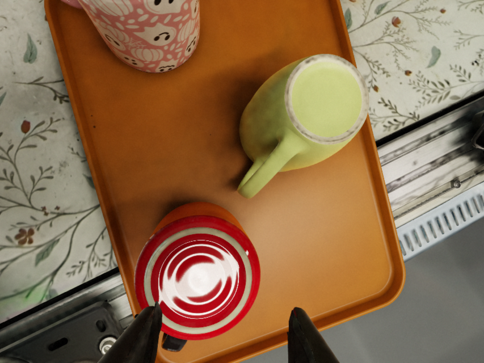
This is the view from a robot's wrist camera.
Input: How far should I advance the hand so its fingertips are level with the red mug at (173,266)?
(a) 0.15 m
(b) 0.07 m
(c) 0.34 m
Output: b
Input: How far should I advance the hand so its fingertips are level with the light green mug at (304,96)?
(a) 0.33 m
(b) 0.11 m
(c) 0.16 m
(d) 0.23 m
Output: b
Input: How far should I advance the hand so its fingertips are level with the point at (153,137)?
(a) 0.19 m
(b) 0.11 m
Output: a
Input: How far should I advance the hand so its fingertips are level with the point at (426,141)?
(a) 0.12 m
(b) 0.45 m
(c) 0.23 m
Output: c
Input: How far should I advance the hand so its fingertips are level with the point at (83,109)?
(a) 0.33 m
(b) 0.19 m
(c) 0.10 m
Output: b
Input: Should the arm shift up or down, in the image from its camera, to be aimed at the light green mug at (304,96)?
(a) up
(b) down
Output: a
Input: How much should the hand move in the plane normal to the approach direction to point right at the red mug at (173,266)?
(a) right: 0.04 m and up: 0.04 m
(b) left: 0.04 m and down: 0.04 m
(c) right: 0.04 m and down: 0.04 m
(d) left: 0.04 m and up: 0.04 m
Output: b
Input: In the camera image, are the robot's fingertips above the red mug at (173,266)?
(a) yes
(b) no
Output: b
